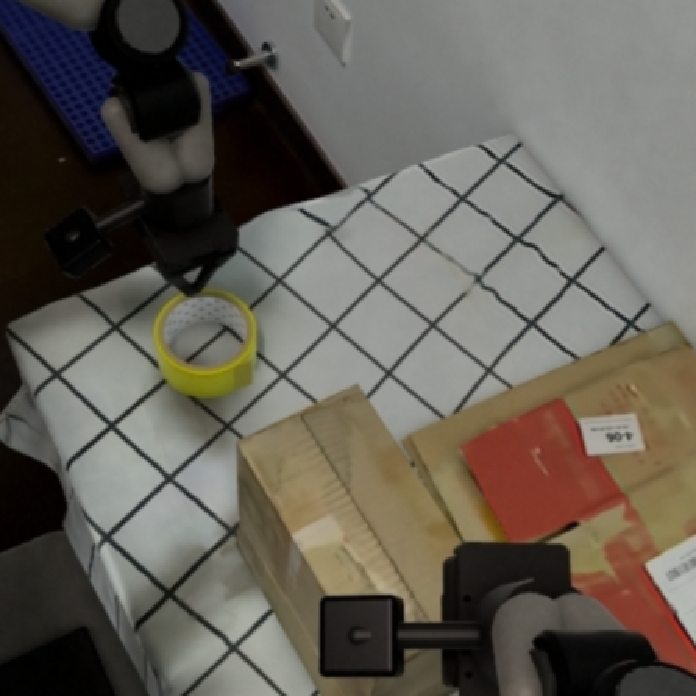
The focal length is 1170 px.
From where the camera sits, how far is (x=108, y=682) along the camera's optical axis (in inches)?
50.99

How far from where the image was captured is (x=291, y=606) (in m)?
0.95

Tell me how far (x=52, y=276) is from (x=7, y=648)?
0.67 m

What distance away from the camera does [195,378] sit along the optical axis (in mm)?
1075

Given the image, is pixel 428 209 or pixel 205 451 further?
pixel 428 209

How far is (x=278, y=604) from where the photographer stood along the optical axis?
3.219ft

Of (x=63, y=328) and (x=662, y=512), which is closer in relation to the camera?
(x=662, y=512)

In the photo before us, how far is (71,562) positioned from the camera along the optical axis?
137.2cm

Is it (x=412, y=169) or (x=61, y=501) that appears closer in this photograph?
(x=412, y=169)

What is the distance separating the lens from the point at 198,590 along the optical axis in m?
1.01

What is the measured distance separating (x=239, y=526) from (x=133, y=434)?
0.496 ft

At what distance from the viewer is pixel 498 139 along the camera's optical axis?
1299 millimetres

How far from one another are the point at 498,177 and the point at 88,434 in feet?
1.70

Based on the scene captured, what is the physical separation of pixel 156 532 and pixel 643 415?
46.5 cm

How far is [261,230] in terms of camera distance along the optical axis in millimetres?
1211

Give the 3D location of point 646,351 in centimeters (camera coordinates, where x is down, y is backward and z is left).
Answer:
(0.4, -115.6, -29.9)

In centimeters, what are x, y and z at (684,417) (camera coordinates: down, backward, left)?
(6.6, -110.3, -32.1)
